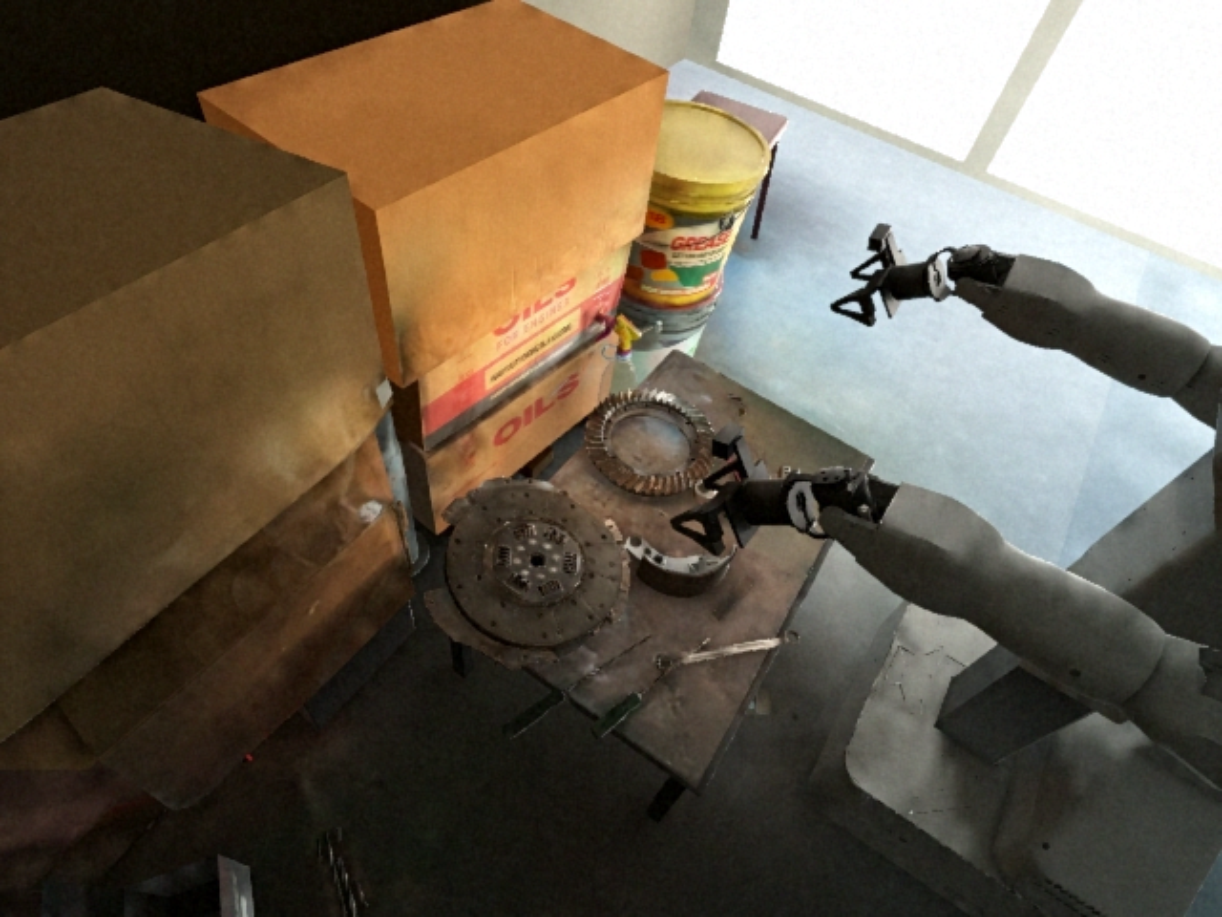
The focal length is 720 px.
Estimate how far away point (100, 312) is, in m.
0.641
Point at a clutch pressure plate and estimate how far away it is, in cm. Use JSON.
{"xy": [453, 618], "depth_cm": 114.5}
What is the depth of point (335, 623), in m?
1.149
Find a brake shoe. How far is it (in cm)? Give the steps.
Position in the image: (674, 577)
Edges: (636, 563), (725, 573)
Size in pixels = √((725 - 636)² + (573 - 563)²) = 90 px
Actual size ≈ 16.1 cm
Depth = focal length · actual size / size in pixels = 720 · 16.1 / 90 = 128.8 cm
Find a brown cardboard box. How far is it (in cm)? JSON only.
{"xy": [165, 732], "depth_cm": 91.7}
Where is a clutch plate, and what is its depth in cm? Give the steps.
Position in the image: (514, 604)
Edges: (454, 528), (612, 607)
Size in pixels = √((612 - 454)² + (607 - 528)²) = 177 px
Actual size ≈ 30.1 cm
Depth = focal length · actual size / size in pixels = 720 · 30.1 / 177 = 122.4 cm
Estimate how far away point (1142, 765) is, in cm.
110.2
